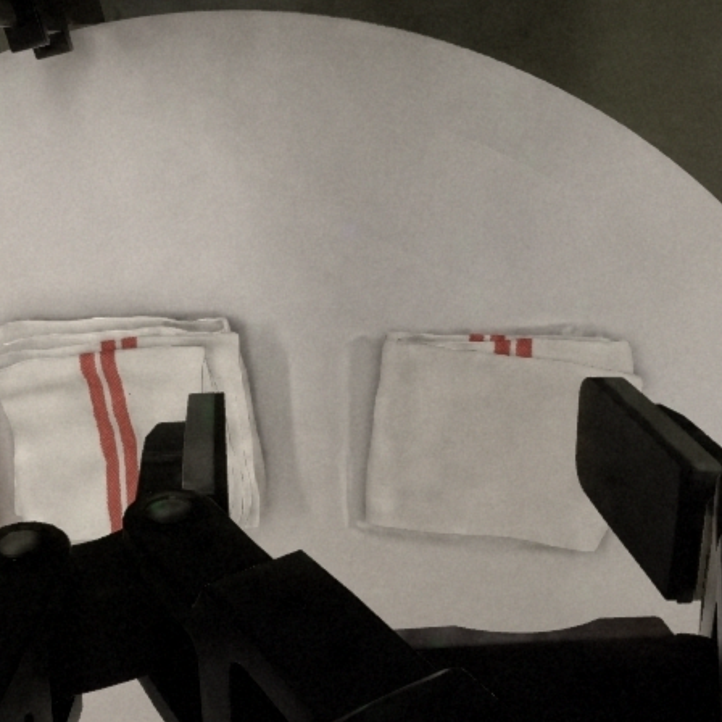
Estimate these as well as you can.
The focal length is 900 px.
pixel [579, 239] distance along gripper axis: 39.4 cm.
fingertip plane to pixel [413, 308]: 41.0 cm.
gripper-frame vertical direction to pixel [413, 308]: Down.
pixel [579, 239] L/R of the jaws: Right.
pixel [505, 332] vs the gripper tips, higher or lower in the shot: Higher.
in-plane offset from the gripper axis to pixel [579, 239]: Right: 20.5 cm, down: 6.1 cm.
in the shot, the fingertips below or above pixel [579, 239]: Below.
